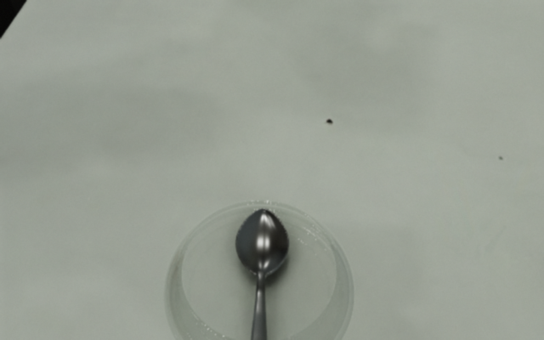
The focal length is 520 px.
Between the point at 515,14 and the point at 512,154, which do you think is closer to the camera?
the point at 512,154

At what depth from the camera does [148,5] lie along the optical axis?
1.345ft

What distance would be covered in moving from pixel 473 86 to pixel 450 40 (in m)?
0.051

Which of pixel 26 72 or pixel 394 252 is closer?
pixel 394 252

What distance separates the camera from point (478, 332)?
0.810 feet

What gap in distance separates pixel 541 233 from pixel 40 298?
265 mm

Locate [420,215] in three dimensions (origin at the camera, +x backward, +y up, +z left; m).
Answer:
(-0.288, -0.025, -0.083)

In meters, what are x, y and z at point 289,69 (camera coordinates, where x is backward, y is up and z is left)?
(-0.364, 0.071, -0.012)

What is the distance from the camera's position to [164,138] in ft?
1.055

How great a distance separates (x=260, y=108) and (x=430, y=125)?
11.1 cm

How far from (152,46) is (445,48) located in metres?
0.216

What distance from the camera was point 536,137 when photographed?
1.071ft

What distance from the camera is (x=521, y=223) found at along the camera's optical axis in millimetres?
286

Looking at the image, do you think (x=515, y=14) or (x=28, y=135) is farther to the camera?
(x=515, y=14)

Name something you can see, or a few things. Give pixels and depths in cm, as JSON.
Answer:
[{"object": "spoon", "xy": [267, 230], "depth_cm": 27.6}]

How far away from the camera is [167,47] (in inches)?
14.87

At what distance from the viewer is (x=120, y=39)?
383mm

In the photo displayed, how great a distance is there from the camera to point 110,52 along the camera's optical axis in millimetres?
373
